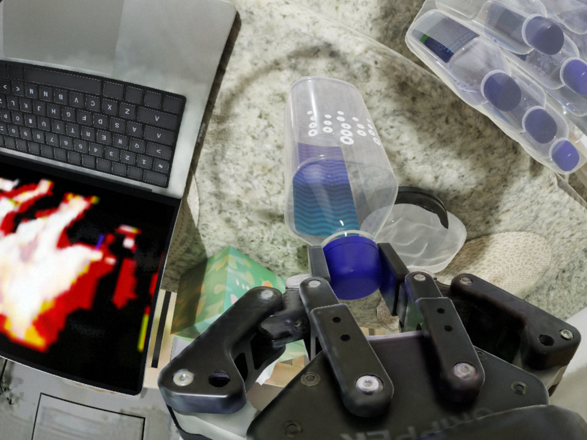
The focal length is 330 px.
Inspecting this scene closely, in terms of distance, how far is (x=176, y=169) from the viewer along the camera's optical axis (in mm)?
322

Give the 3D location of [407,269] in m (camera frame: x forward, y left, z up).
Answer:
(0.136, -0.049, -0.021)

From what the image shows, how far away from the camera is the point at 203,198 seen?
37.4cm

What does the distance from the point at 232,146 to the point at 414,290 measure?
0.256 metres

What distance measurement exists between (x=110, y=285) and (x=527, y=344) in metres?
0.318

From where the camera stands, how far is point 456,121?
30.2 centimetres

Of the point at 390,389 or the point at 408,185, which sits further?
the point at 408,185

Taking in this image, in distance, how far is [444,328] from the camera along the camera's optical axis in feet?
0.283

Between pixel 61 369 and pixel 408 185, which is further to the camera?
pixel 408 185

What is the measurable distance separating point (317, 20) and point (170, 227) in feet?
0.813

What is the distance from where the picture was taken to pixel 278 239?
0.431 metres

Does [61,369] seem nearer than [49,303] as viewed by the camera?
Yes

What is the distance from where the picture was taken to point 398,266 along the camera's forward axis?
139 millimetres

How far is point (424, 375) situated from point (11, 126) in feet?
1.367

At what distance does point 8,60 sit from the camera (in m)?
0.205

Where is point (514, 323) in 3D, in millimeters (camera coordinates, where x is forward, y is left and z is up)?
(94, -78, -36)

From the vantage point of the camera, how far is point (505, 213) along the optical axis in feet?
1.334

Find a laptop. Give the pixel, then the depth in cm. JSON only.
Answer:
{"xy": [121, 81], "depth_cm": 24.7}
